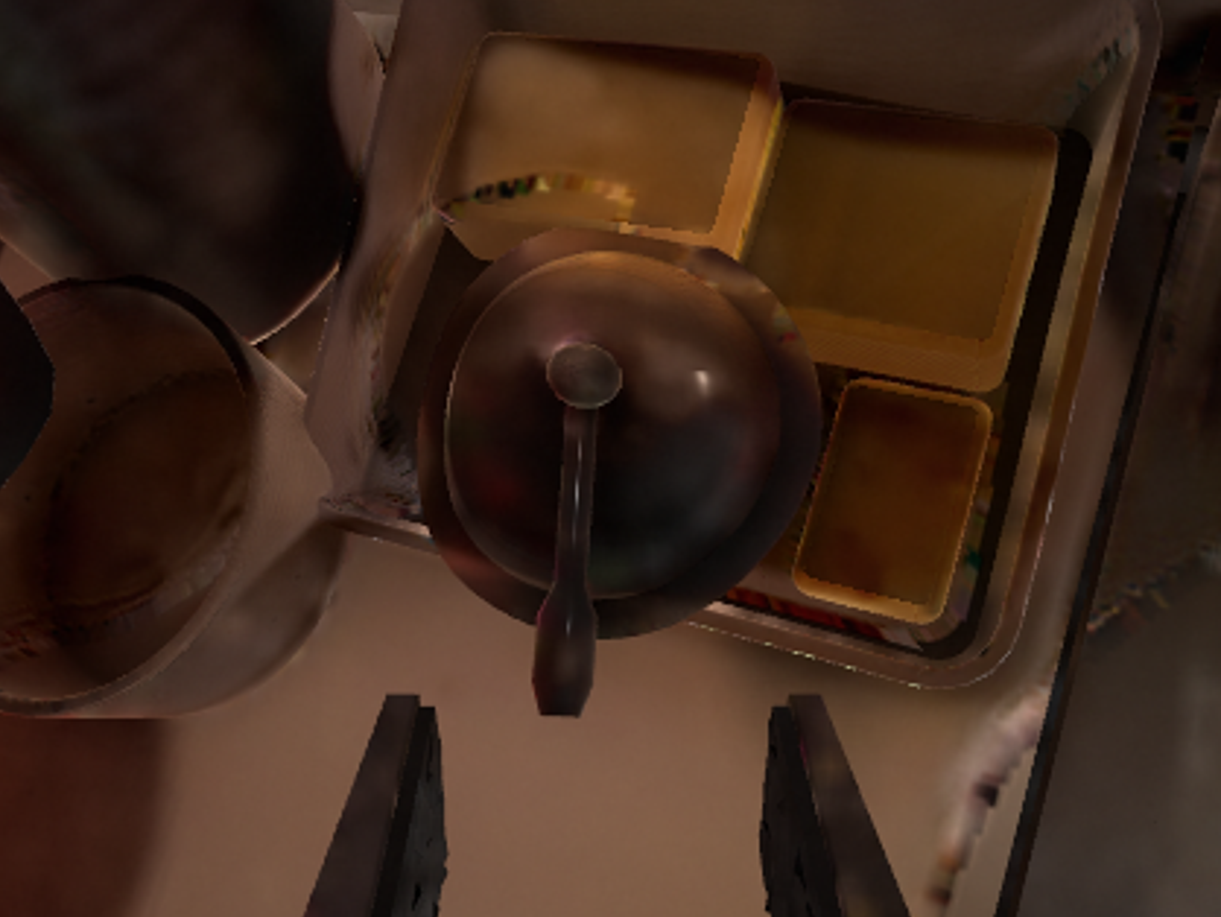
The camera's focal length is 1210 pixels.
estimated width of the amber rectangular block @ x=971, y=200 (cm) ... 4
the amber rectangular block @ x=971, y=200 camera distance (cm) ... 19
